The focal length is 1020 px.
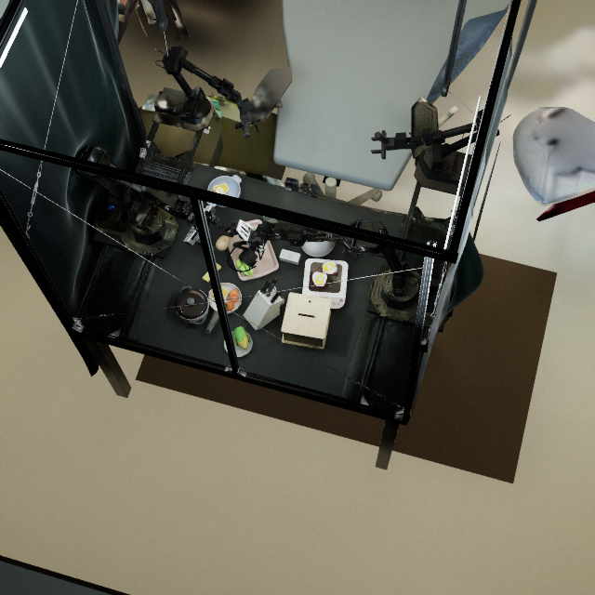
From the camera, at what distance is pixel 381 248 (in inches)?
126.47

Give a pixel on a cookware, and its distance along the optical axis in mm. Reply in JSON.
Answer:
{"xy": [184, 312], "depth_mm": 3532}

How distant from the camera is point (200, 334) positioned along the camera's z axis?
3573 millimetres

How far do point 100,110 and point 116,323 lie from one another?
750 millimetres

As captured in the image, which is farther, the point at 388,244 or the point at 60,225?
the point at 60,225

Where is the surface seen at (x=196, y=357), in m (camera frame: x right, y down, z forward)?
(-0.350, 0.208, 3.540)

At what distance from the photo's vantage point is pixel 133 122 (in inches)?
144.06

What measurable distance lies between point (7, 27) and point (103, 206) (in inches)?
47.85

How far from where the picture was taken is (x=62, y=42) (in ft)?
9.643

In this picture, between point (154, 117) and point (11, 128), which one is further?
point (154, 117)

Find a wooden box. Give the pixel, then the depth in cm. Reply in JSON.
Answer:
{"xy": [310, 311], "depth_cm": 348.0}

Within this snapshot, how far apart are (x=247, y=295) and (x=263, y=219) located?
0.295 metres

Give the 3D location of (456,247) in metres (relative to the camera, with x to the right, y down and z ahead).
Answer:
(0.352, -0.110, 2.261)

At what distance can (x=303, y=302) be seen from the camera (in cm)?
349.4

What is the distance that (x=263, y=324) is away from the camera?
3559 millimetres

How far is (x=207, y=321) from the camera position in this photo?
3592 mm

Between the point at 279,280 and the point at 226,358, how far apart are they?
0.347 m

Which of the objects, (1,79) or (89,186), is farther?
(89,186)

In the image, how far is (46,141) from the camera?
9.570 ft
